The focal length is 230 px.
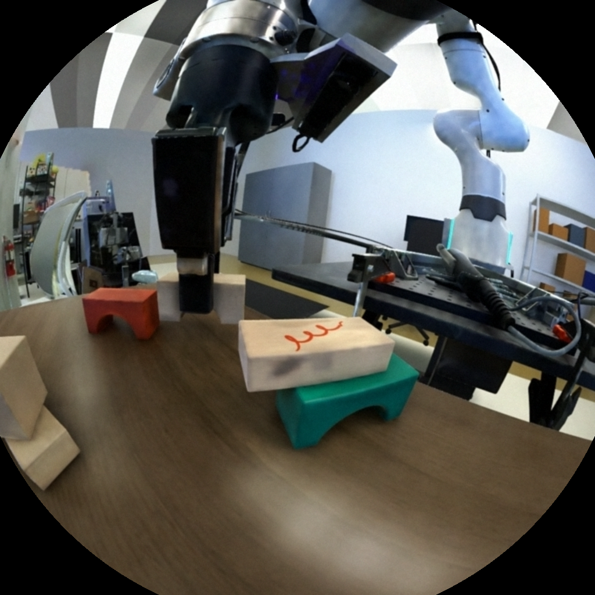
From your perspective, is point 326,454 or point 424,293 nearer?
point 326,454

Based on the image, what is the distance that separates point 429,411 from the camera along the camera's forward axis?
102 millimetres

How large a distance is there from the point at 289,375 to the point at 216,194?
0.257 feet

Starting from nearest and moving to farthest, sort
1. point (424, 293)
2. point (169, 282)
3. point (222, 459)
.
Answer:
point (222, 459)
point (169, 282)
point (424, 293)

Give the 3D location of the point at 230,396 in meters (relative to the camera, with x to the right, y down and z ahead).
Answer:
(-0.034, 0.051, 0.106)

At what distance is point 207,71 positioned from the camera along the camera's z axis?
0.075 metres

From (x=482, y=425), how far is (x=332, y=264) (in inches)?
15.73

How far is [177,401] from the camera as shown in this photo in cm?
9.4

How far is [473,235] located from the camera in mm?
350

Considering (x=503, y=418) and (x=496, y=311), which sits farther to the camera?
(x=496, y=311)

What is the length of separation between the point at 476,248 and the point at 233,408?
48.7 centimetres

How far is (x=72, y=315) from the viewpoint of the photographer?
14.4cm

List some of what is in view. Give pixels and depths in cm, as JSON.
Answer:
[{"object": "natural flat block", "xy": [299, 351], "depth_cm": 7.3}, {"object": "green arch block", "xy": [307, 413], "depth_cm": 7.2}, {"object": "red building block", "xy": [146, 312], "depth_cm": 13.7}, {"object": "natural arch block", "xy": [225, 287], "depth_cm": 14.0}]

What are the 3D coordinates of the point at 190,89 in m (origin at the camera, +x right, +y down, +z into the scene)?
(-0.061, -0.118, 0.079)

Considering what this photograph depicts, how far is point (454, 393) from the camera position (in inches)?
8.69

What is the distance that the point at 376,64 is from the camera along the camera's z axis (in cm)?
7.2

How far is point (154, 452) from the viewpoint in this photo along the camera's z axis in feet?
0.204

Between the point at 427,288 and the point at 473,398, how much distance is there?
53.38 inches
